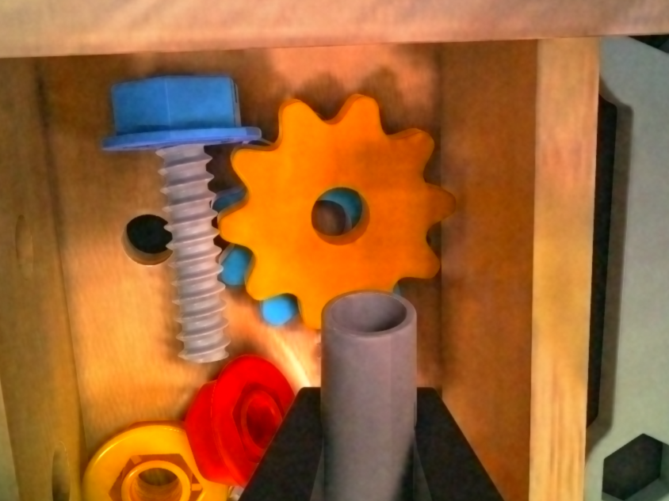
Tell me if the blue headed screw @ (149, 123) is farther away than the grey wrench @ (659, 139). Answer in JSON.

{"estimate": false}

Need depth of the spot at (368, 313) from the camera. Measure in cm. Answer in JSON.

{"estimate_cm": 11.8}

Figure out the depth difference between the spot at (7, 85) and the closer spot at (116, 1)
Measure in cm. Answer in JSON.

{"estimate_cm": 8.3}

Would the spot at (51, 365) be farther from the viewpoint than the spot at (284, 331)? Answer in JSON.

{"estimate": false}

